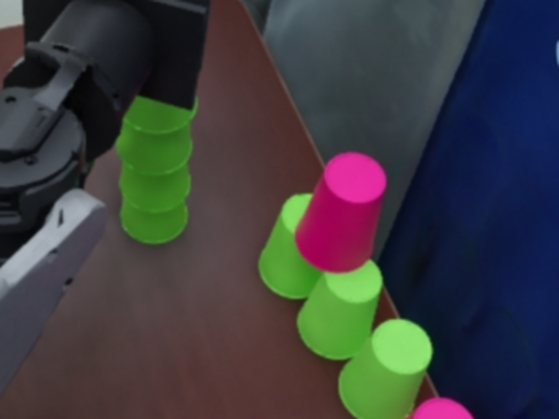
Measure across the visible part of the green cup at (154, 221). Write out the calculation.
Physical size ≈ 5.8 cm
Edge pixels: (120, 221), (186, 221)
Apparent size = 186 - 120 = 66 px
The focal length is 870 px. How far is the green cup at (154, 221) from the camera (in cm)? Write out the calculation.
Distance from the camera = focal length * physical size / apparent size = 870 * 5.8 / 66 = 76.5 cm
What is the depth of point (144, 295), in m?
0.73
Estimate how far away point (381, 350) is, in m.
0.61
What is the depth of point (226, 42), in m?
0.90
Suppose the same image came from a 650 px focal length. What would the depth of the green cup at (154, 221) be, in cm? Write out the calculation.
Distance from the camera = focal length * physical size / apparent size = 650 * 5.8 / 66 = 57.1 cm
